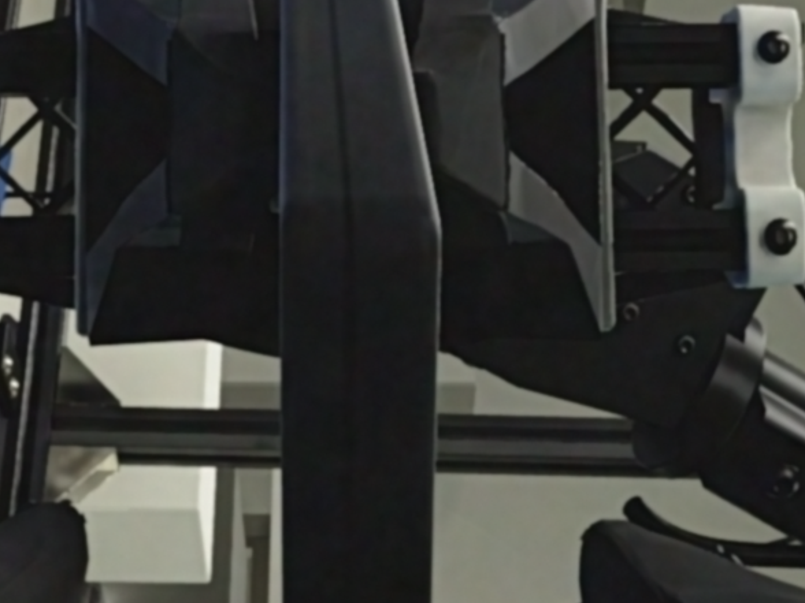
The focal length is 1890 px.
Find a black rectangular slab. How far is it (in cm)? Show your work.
Position in the image: (340, 256)
Edge pixels: (280, 384), (436, 384)
Size in pixels = 436 − 280 = 156 px
Real size ≈ 1.4 cm
Depth = focal length × real size ÷ size in pixels = 1890 × 1.4 ÷ 156 = 17.0 cm
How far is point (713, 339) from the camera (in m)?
0.446
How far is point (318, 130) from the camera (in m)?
0.182
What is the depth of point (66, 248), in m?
0.309
